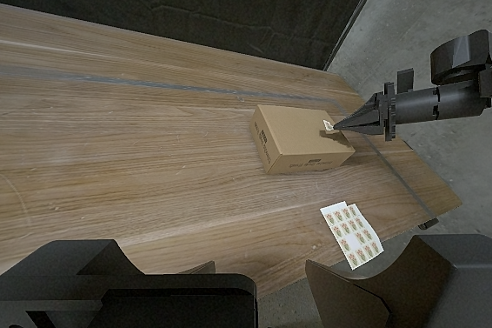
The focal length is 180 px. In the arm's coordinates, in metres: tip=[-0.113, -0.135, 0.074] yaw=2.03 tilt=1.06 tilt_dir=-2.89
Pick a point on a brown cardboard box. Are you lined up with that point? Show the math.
Brown cardboard box: pixel (302, 130)
Spot straight below the gripper: (226, 279)
Offset right in the picture ≈ 0.130 m
Offset up in the picture ≈ 0.268 m
Picture right, in the arm's axes = (cos(yaw), sin(yaw)) = (cos(2.03), sin(2.03)) = (-0.443, 0.896)
Picture up, in the arm's axes = (-sin(yaw), cos(yaw)) = (-0.896, -0.443)
Move = offset right × picture right + offset up × picture up = 0.130 × (-0.443, 0.896) + 0.268 × (-0.896, -0.443) = (-0.298, -0.002) m
New position = tip + move = (-0.113, -0.135) + (-0.298, -0.002) = (-0.411, -0.137) m
Length of the move = √((-0.298)² + (-0.002)²) = 0.298 m
Lined up (within 0.02 m)? 0.298 ≥ 0.02, so no
